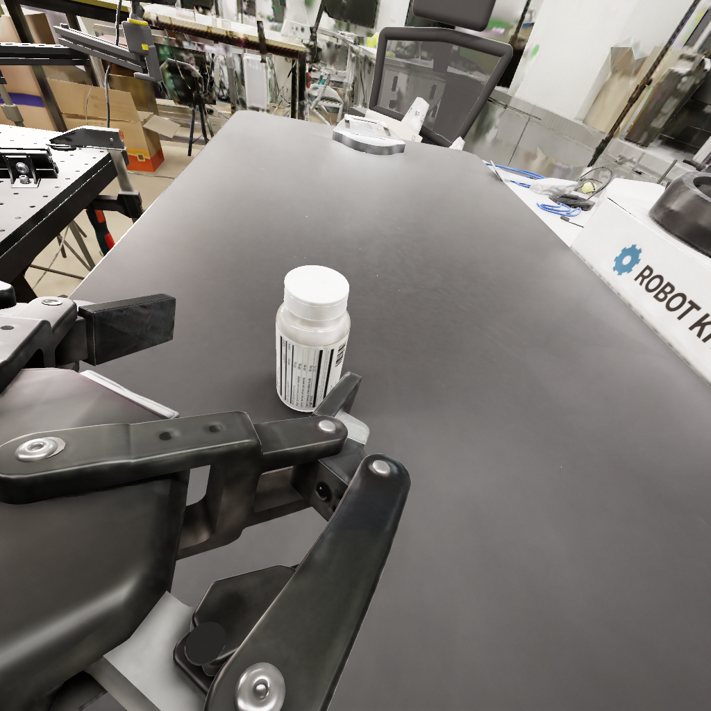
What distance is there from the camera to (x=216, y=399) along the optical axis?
0.826 ft

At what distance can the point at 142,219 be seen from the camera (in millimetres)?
411

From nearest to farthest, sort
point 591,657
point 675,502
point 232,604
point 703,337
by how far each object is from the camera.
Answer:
point 232,604
point 591,657
point 675,502
point 703,337

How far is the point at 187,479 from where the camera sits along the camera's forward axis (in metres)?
0.069

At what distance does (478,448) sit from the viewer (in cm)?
26.2

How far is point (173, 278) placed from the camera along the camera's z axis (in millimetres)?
342

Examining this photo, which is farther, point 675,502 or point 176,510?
point 675,502

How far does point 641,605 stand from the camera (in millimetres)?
203

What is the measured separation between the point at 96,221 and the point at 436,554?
734mm

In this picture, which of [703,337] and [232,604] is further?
[703,337]

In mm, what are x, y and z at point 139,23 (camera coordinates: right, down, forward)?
(-411, -632, 613)

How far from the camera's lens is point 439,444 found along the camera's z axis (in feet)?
0.846

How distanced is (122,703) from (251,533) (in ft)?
0.531

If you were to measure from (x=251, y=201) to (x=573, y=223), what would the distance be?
717 mm

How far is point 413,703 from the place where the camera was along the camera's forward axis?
0.513 feet

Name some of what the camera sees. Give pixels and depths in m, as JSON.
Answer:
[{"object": "metal plate", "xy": [372, 138], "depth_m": 0.805}]

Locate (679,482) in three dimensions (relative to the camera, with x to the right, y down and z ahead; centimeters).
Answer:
(27.4, 10.8, 27.2)

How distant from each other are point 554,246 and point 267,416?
1.939 feet
